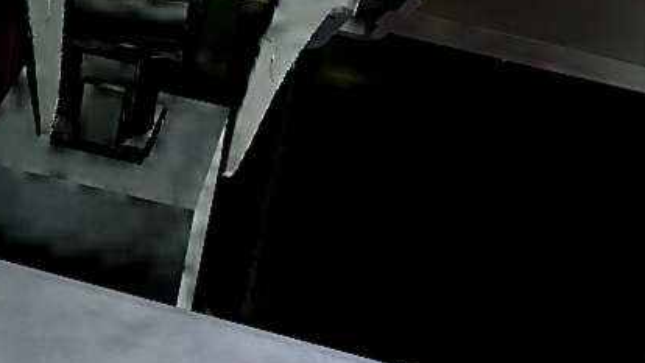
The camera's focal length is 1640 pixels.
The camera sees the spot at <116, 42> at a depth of 38.6 inches.
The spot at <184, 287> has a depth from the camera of 41.2 inches.
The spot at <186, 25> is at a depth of 37.5 inches.
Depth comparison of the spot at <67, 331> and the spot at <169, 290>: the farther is the spot at <169, 290>.
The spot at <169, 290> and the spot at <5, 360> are 8.1 inches apart.
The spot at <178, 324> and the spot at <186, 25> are 7.4 inches apart.
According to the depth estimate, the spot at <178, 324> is 34.1 inches from the camera.
